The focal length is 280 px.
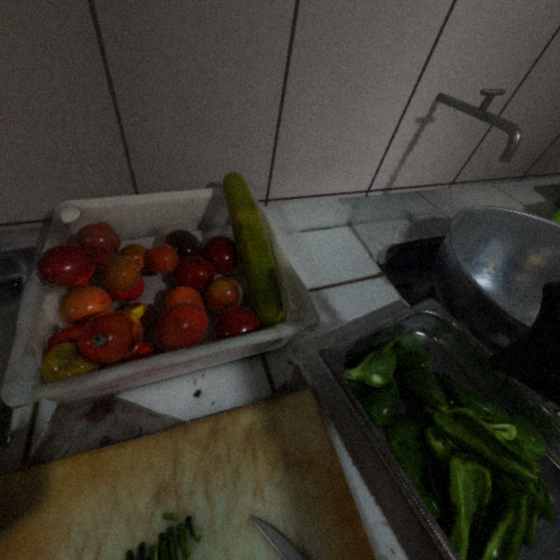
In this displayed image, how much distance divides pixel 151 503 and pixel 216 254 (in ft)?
1.207

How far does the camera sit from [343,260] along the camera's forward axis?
0.700 metres

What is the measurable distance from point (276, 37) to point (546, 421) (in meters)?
0.774

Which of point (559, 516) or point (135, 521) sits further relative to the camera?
point (559, 516)

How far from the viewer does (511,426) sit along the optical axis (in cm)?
44.8

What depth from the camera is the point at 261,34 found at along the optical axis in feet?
1.526

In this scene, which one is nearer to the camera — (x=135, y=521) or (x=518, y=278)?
(x=135, y=521)

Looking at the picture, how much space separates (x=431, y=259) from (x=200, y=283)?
0.674 metres

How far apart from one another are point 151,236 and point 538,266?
38.93 inches

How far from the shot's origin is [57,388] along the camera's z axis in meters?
0.324

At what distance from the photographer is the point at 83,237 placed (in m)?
0.442

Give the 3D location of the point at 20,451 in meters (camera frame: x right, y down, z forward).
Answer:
(-0.347, 0.222, 0.369)

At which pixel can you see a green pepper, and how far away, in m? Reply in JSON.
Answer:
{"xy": [490, 537], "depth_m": 0.388}

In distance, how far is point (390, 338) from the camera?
0.565 m

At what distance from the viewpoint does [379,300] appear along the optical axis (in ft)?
2.086

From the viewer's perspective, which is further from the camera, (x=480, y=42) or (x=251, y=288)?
(x=480, y=42)

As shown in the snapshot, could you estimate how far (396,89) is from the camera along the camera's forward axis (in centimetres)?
65.1

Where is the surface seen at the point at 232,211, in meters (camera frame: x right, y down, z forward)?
(-0.102, -0.147, 0.549)

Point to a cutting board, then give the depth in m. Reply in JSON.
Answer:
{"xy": [212, 477], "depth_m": 0.386}
